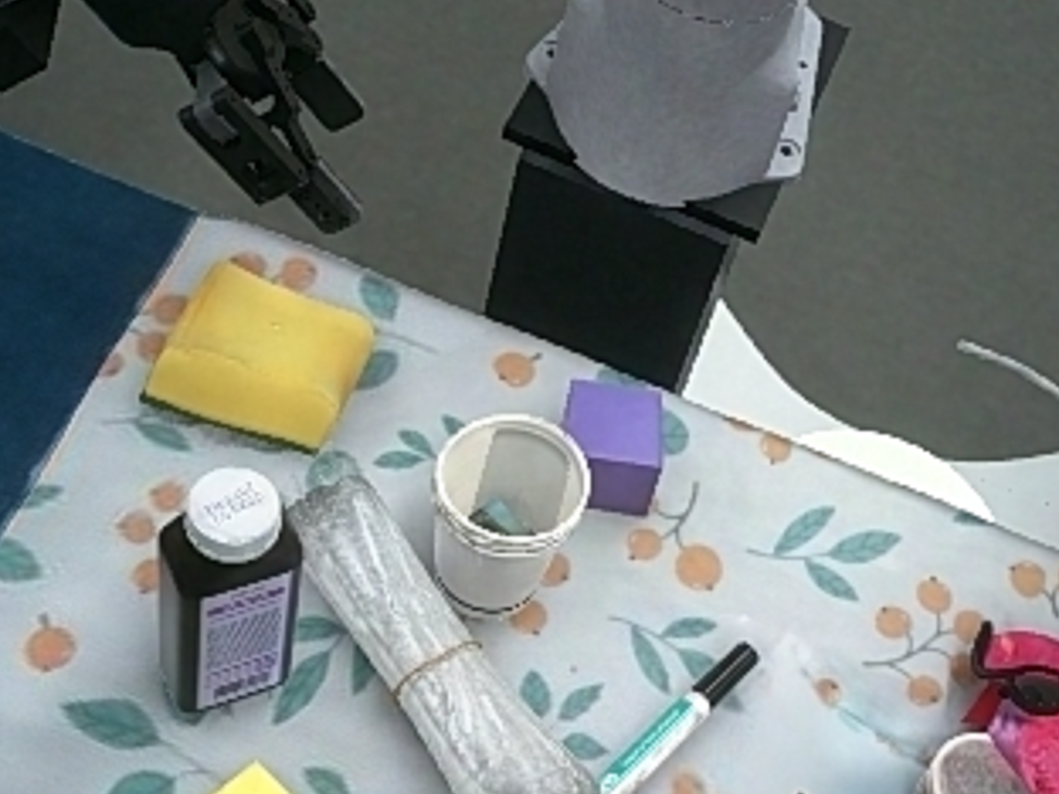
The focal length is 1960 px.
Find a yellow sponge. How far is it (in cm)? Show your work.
Pixel: (225, 371)
Endpoints: (173, 327), (348, 398)
Apparent span = √((348 - 173)² + (398 - 327)²) = 189 px
Actual span ≈ 10.0 cm
Distance = focal length · actual span / apparent span = 1960 · 10.0 / 189 = 103.7 cm
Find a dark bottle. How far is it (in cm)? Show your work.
Pixel: (229, 639)
Endpoints: (156, 605), (298, 605)
Apparent span = 298 - 156 = 142 px
Actual span ≈ 6.4 cm
Distance = focal length · actual span / apparent span = 1960 · 6.4 / 142 = 88.3 cm
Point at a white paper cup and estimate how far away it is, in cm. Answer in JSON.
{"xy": [466, 581], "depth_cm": 98.9}
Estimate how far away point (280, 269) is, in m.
1.120
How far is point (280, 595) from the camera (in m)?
0.891
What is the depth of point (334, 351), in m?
1.060
